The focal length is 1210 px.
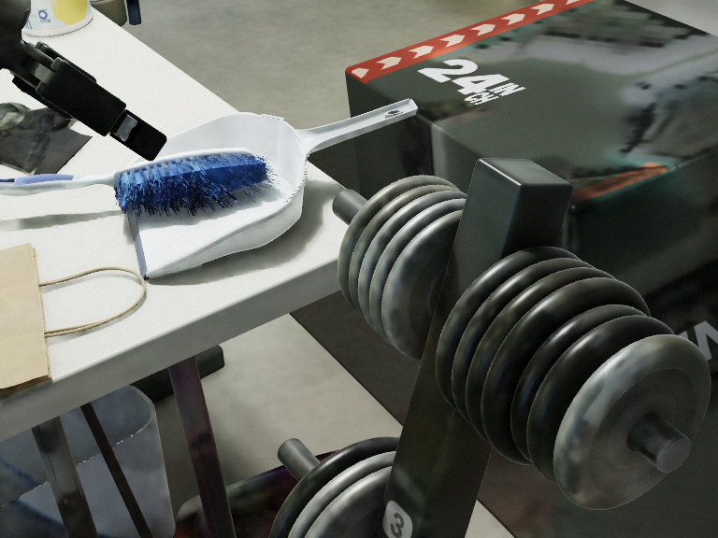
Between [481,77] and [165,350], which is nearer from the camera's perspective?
[165,350]

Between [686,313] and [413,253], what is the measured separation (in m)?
1.478

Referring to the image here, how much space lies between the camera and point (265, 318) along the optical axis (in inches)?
47.60

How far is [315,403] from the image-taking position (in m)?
2.393

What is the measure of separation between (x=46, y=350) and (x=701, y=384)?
0.623 m

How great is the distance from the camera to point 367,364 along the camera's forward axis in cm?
246.1

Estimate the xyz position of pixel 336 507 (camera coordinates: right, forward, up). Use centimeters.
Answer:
(-1.7, 91.5, -18.0)

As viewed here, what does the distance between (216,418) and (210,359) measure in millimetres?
150

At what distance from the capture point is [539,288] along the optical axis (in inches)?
29.92

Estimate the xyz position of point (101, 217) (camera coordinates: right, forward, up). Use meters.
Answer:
(-0.285, 1.341, 0.057)

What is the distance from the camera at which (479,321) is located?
2.525 ft

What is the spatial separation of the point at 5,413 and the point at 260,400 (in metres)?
1.338

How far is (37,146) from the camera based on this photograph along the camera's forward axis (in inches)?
58.25

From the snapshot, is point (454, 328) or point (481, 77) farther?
point (481, 77)

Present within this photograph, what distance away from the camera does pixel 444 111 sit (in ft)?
7.476

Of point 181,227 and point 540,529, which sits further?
point 540,529

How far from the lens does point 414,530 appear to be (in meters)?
0.895
